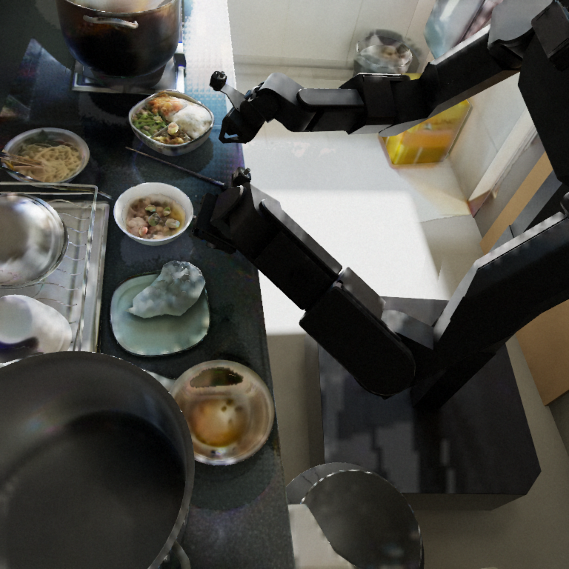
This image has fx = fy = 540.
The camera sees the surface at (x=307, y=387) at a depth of 1704 millimeters.
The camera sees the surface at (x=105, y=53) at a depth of 1185 millimeters.
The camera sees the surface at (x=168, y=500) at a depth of 822 millimeters.
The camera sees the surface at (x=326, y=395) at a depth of 1503 millimeters.
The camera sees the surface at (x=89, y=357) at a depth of 689 millimeters.
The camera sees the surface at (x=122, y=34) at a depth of 1150 millimeters.
